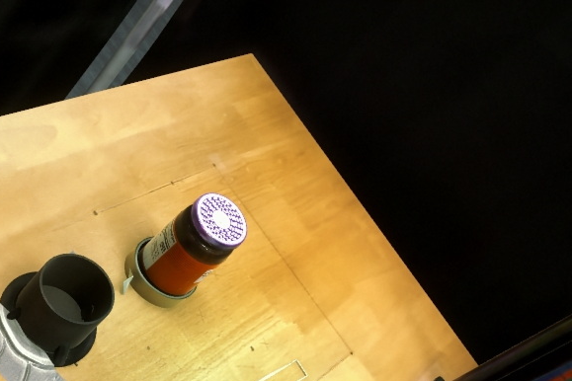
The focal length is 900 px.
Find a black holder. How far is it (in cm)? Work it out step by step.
Pixel: (51, 313)
Edge pixels: (28, 339), (101, 267)
Span in pixels = √((101 − 28)² + (339 − 267)²) = 103 px
Actual span ≈ 9.8 cm
Depth = focal length × actual span / span in pixels = 900 × 9.8 / 103 = 85.6 cm
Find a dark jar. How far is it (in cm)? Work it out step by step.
Pixel: (186, 256)
Edge pixels: (159, 231), (203, 279)
Span in pixels = √((203 − 159)² + (279 − 231)²) = 65 px
Actual span ≈ 7.0 cm
Depth = focal length × actual span / span in pixels = 900 × 7.0 / 65 = 96.9 cm
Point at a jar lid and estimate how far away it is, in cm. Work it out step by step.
Pixel: (220, 228)
Edge pixels: (197, 199), (241, 243)
Span in pixels = √((241 − 197)² + (243 − 199)²) = 62 px
Actual span ≈ 6.5 cm
Depth = focal length × actual span / span in pixels = 900 × 6.5 / 62 = 94.4 cm
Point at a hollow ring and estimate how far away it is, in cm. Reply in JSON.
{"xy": [144, 286], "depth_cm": 98.4}
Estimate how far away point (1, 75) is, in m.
1.554
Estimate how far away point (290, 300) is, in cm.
114.2
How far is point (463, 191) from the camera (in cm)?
136.1
